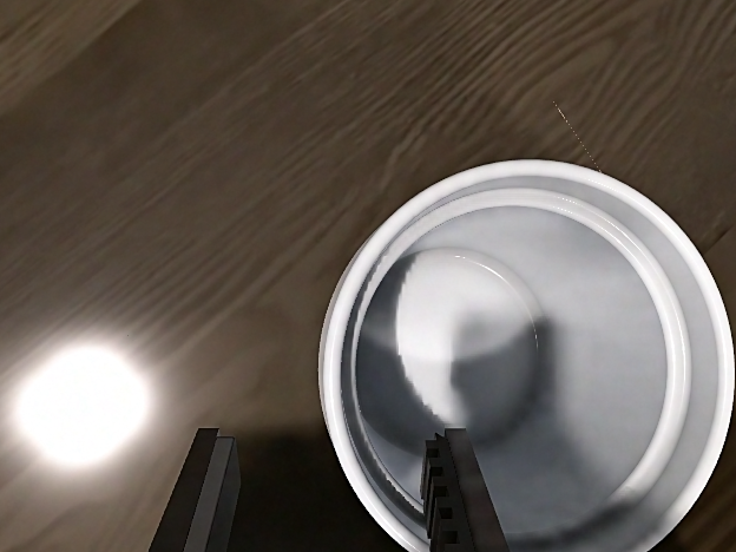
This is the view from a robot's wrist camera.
So how far away from us is the white round container near (529, 257) in this picture?
Answer:
approx. 0.154 metres
From the camera, how far is point (85, 84)?
Answer:
approx. 0.158 metres
how far is it the white round container near (529, 257) to point (454, 431)
Answer:
approx. 0.077 metres
